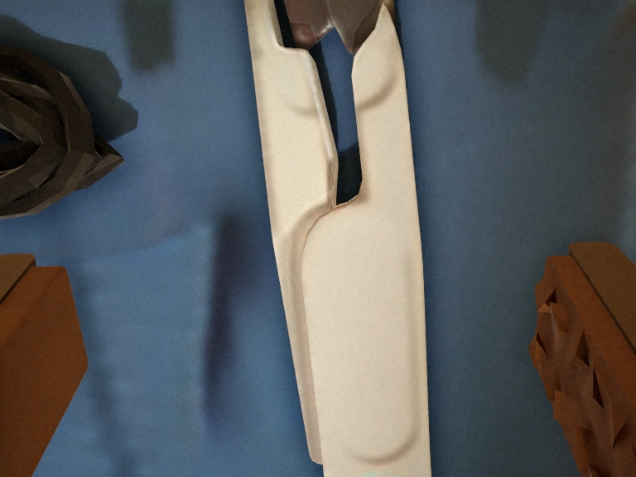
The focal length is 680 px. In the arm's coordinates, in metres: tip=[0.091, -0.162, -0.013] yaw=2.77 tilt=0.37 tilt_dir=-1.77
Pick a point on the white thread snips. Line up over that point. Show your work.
White thread snips: at (339, 374)
Where the gripper would land: (328, 265)
Offset right in the image ~ 0.002 m
Offset up in the image ~ -0.015 m
Image right, in the arm's axes = (cos(yaw), sin(yaw)) = (cos(2.77), sin(2.77)) = (-0.932, 0.363)
Image up, in the arm's axes = (-sin(yaw), cos(yaw)) = (-0.363, -0.932)
Move = offset right * image right + offset up * image up = 0.002 * (-0.932, 0.363) + (-0.015) * (-0.363, -0.932) = (0.004, 0.015) m
Target = tip + move = (0.091, -0.162) + (0.004, 0.015) = (0.095, -0.147) m
Length of the move = sqrt(0.004**2 + 0.015**2) = 0.016 m
Lined up before moving (within 0.02 m)? 0.016 < 0.02, so yes
